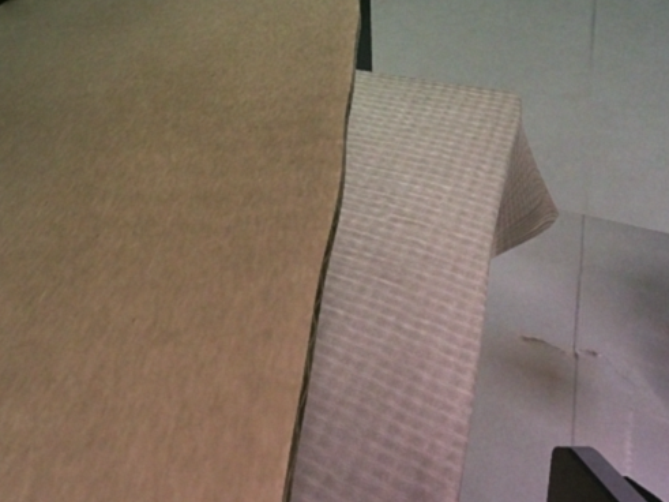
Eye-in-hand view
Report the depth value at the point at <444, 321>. Looking through the camera, the point at <444, 321> is about 22.6 cm away.
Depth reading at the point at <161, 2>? The point at <161, 2> lies at roughly 12.5 cm from the camera.
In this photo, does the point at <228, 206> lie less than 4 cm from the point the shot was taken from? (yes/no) No.
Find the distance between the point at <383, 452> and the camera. The z-distance from the camera to the point at <383, 452> is 19.9 cm.
